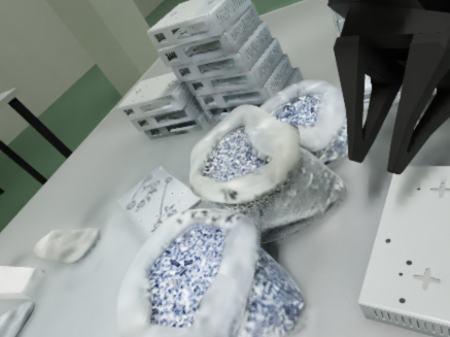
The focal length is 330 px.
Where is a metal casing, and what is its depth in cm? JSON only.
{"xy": [202, 11], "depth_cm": 42.2}
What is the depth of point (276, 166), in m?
0.296
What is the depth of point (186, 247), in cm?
31.4
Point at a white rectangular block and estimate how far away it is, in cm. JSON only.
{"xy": [10, 289], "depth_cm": 46.3}
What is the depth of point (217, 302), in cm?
24.7
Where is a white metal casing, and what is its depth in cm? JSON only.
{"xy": [438, 260], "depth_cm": 23.3}
